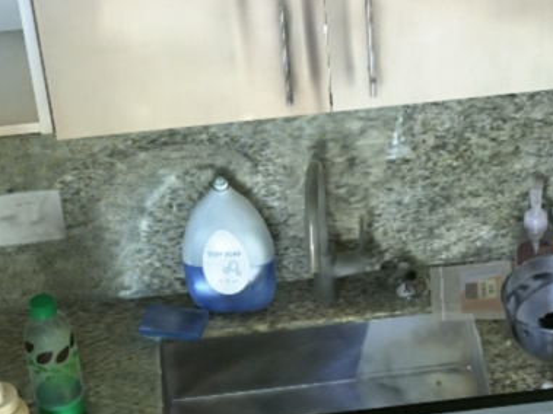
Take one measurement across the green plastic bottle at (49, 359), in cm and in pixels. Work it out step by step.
True span ≈ 8.2 cm
Edge pixels: (27, 364), (77, 354)
Apparent span = √((77 - 27)² + (364 - 354)²) = 51 px
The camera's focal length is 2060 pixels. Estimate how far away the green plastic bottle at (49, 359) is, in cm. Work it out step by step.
Depth = focal length × true span / apparent span = 2060 × 8.2 / 51 = 331.2 cm
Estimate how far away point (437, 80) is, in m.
3.16
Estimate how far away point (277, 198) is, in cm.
363.5
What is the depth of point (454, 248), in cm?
375.9
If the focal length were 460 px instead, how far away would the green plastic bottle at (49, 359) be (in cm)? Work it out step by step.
Depth = focal length × true span / apparent span = 460 × 8.2 / 51 = 74.0 cm
